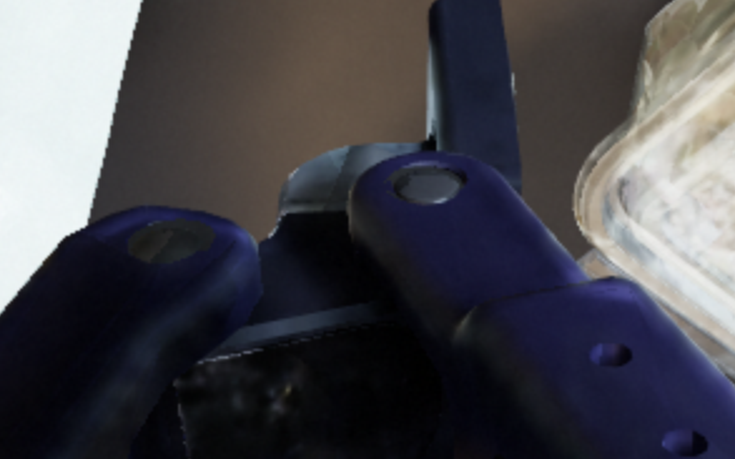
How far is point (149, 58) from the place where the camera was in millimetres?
433

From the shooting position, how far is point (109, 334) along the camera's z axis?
110 millimetres

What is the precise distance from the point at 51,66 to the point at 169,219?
0.23m

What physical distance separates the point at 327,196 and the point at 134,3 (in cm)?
27.5

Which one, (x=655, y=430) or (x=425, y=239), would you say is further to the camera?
(x=425, y=239)

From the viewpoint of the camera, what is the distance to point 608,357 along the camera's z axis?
10.0cm

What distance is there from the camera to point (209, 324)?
116mm

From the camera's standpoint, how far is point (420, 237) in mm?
117

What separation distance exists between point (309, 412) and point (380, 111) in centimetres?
32.0

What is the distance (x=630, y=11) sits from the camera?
0.42 m

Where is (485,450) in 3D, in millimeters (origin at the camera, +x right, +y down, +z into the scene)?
(7, 13, 103)

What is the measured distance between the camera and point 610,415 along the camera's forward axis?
93 mm

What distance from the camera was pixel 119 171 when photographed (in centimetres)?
45.6

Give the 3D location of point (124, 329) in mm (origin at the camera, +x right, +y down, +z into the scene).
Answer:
(-15, 6, 111)

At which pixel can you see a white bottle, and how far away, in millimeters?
(1, 76), 341 millimeters

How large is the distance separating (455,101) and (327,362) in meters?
0.03
